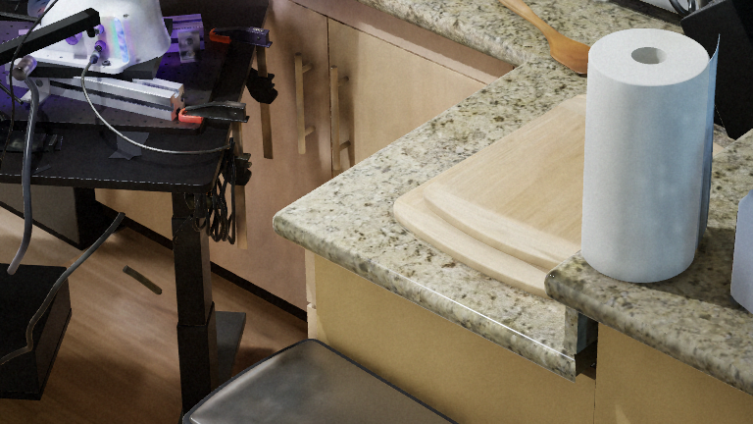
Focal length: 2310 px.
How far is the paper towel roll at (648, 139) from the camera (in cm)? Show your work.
Actual size ≈ 30.8 cm
Edge pixels: (640, 282), (655, 28)
Size in pixels = √((655 - 640)² + (282 - 28)²) = 254 px
Depth = focal length · actual size / size in pixels = 2310 · 30.8 / 254 = 280.1 cm
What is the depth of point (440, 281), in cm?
301.5
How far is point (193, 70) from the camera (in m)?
3.695
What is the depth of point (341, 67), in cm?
386.9
